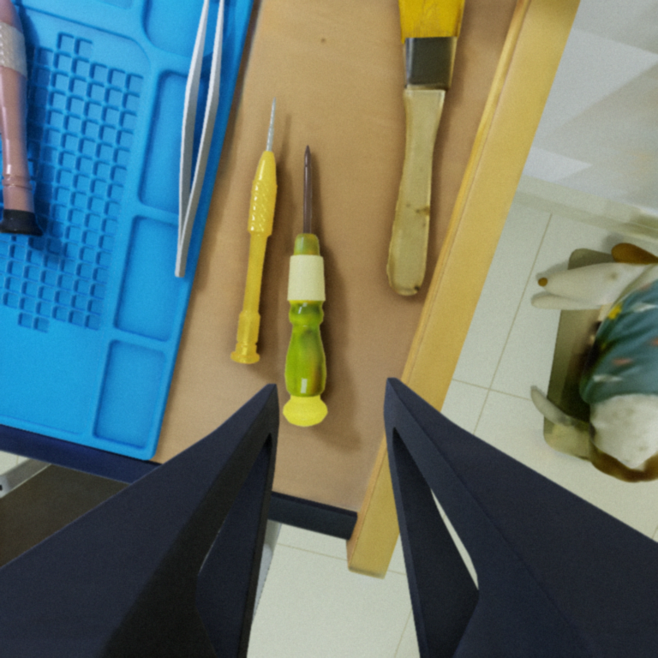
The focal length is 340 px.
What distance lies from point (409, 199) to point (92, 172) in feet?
0.469

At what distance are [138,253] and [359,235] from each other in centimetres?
10.3

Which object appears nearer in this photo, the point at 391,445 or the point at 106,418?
the point at 391,445

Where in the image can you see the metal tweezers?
(189, 212)

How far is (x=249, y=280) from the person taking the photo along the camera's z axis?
15.2 centimetres

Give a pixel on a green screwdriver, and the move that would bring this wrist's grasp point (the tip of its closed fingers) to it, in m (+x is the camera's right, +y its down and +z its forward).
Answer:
(303, 272), offset (-0.012, -0.045, 0.041)

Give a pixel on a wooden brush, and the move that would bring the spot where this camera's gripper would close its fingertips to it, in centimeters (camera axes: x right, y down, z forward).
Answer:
[437,21], offset (4.4, -14.8, 3.5)

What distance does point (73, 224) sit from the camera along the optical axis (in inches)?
6.11

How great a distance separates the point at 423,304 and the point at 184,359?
0.391ft

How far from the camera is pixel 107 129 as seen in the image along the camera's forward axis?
0.494 feet

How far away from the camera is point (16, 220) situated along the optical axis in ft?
0.468

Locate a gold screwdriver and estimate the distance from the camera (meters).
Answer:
(263,222), 0.147 meters

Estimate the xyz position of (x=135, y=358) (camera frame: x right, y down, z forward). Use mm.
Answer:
(-94, 14, 166)

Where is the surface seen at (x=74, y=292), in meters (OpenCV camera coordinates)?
(-0.120, -0.017, 0.160)

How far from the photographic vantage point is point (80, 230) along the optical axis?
157mm

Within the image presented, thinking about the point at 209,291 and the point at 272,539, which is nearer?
the point at 209,291

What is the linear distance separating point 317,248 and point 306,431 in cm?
9.1

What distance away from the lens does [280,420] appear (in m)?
0.172

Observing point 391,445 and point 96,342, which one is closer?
point 391,445

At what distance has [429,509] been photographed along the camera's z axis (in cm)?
8.1

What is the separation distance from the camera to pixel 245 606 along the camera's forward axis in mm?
73
